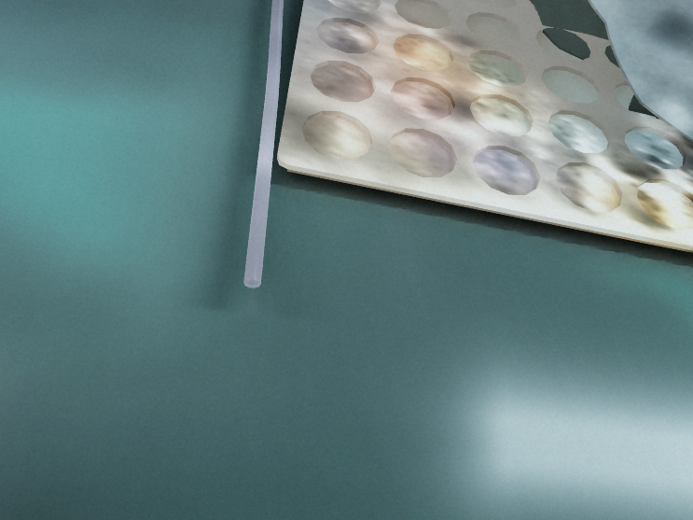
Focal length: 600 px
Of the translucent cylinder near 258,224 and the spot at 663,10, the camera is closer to the translucent cylinder near 258,224.
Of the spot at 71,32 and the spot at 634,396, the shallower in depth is the spot at 634,396.
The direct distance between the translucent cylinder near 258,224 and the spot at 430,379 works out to 56mm.
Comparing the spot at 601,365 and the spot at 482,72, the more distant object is the spot at 482,72.
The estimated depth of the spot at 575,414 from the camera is 144mm.
